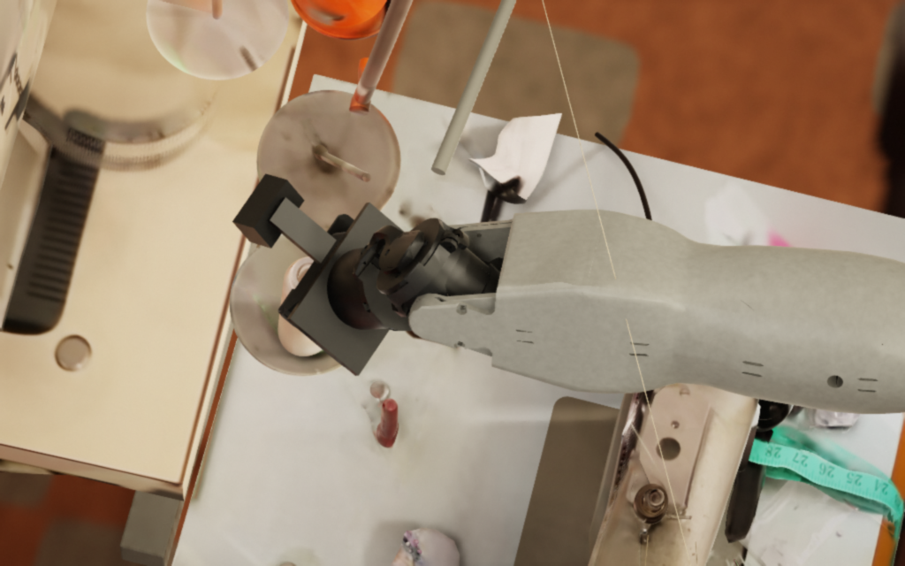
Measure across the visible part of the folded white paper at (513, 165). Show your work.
True size ≈ 7.8 cm
Edges: (487, 189), (558, 125)
Apparent size = √((558 - 487)² + (189 - 125)²) = 96 px
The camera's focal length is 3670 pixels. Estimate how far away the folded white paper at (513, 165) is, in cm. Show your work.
Depth = focal length × true size / apparent size = 3670 × 7.8 / 96 = 298.2 cm
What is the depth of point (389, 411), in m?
2.802
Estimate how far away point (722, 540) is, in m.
2.854
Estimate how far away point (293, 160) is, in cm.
274.7
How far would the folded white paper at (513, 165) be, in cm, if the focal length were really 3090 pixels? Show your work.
Depth = focal length × true size / apparent size = 3090 × 7.8 / 96 = 251.1 cm
